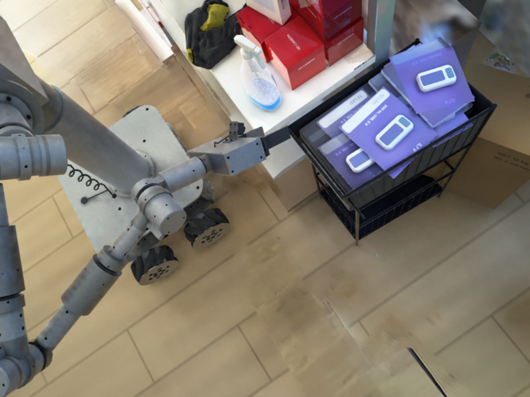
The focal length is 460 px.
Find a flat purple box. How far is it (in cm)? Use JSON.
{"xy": [430, 61], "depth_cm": 116.8}
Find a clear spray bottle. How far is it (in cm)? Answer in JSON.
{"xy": [258, 84], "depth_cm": 108.3}
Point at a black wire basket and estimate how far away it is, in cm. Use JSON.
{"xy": [389, 204], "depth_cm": 178.2}
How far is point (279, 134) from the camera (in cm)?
91.1
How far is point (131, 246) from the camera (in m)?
0.793
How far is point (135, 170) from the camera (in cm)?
166.2
